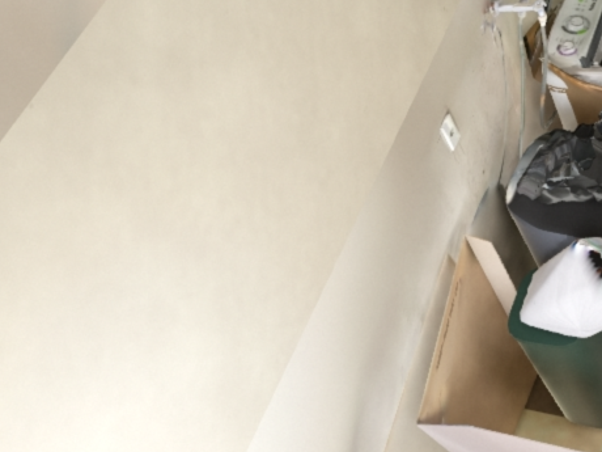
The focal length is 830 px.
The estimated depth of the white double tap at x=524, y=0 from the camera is 3.1 m.
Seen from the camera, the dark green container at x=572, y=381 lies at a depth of 3.1 m.
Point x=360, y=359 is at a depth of 2.6 m.
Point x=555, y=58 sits 3.3 m from the camera.
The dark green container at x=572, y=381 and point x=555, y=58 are 1.3 m apart.
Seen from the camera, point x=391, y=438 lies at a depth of 2.7 m.
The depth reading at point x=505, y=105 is 3.3 m.
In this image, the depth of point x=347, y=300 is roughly 2.5 m.
